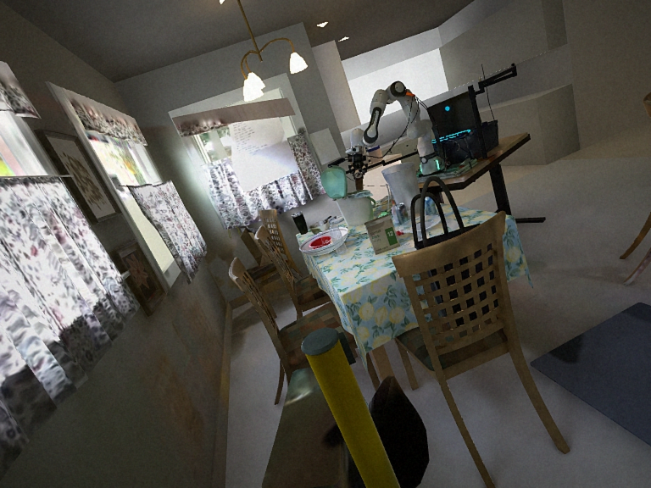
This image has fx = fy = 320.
Is the cardboard food box located at (x=385, y=239) farther from the camera than the black tote bag located at (x=447, y=236), or is it the other way around? Answer: the cardboard food box
How far away does the chair located at (x=467, y=349) sit from the point where this was shot? Answer: 1.29 meters
Can you estimate how far the chair located at (x=467, y=349) is from the cardboard food box located at (x=385, y=239)? Answer: 0.62 meters
What's nearer the camera in this picture, the surface at (x=603, y=440) or the surface at (x=235, y=472)? Answer: the surface at (x=603, y=440)
What depth would a depth sensor at the camera report for the surface at (x=259, y=17)? Answer: 2.82 meters
What's the range from the camera to the surface at (x=83, y=207)? Answer: 1.47 meters
